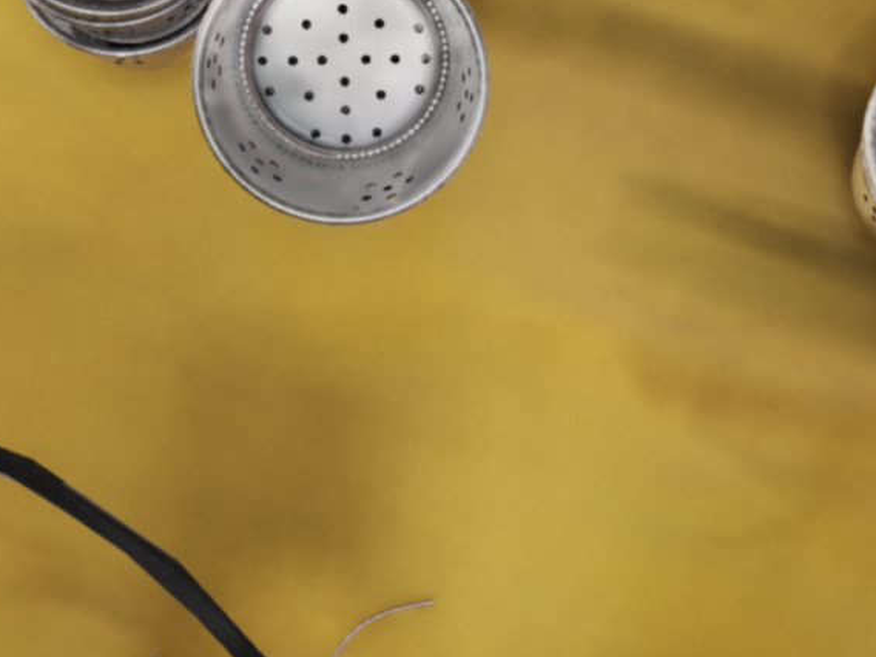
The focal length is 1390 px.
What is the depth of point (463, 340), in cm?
47.5
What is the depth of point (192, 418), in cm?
46.3
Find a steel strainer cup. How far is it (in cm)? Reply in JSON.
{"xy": [458, 65], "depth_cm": 37.6}
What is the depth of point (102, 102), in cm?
49.1
